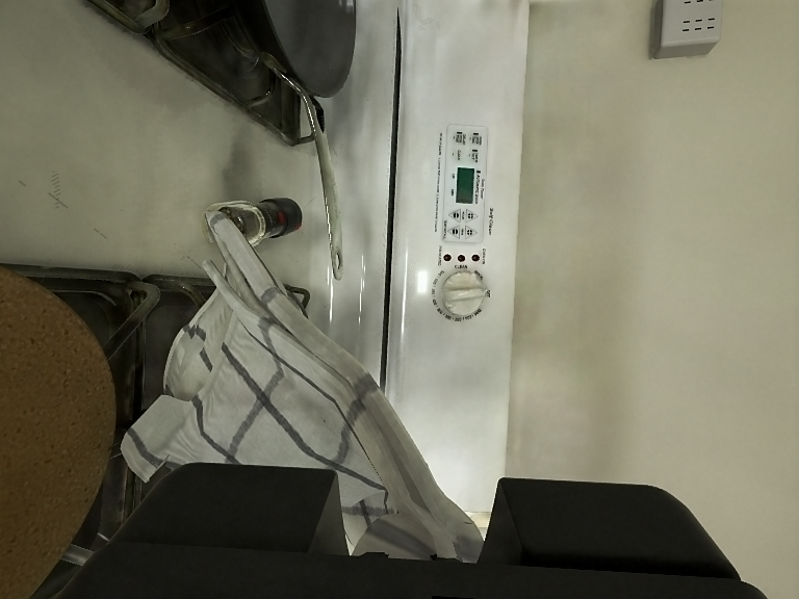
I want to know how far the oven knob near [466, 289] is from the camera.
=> 482 mm
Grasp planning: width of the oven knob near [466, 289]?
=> 59 mm
